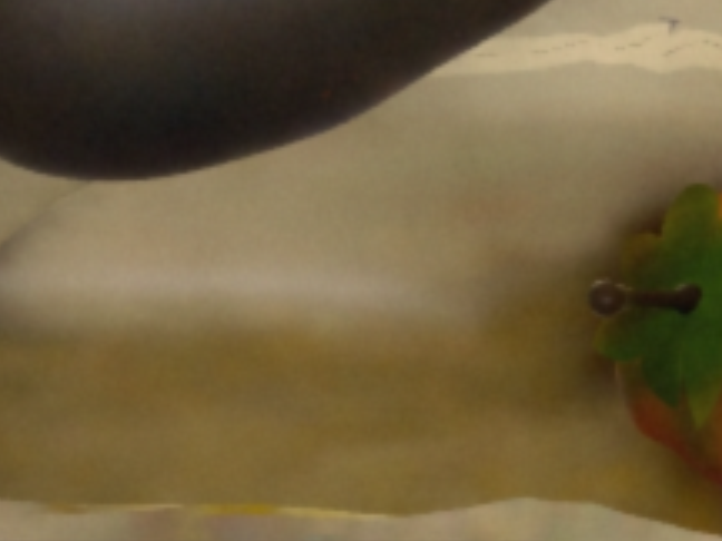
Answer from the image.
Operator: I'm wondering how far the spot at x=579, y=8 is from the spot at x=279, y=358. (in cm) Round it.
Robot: 8
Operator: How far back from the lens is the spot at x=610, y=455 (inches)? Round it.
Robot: 11
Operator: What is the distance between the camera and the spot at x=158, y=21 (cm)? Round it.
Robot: 21
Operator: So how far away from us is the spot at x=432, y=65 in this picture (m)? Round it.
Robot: 0.23
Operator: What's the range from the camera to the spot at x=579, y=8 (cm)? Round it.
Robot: 28
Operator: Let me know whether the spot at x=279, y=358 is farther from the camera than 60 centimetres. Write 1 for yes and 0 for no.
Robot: 0
